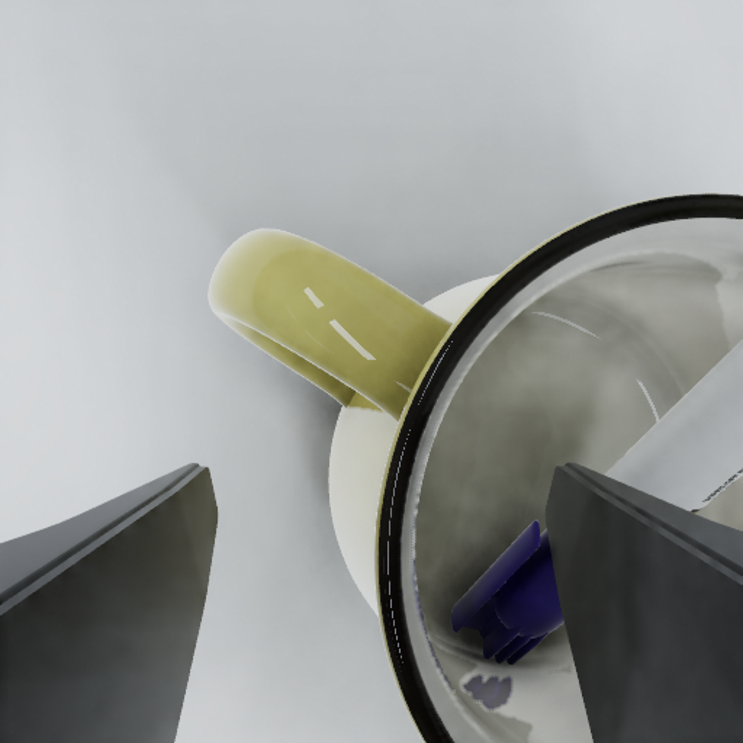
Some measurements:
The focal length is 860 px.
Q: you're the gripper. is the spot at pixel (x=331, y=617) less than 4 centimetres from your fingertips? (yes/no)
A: No.
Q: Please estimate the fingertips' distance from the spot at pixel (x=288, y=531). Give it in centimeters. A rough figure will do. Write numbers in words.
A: Eight centimetres.
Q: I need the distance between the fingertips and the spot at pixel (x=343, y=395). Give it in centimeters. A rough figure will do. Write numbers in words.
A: Six centimetres.
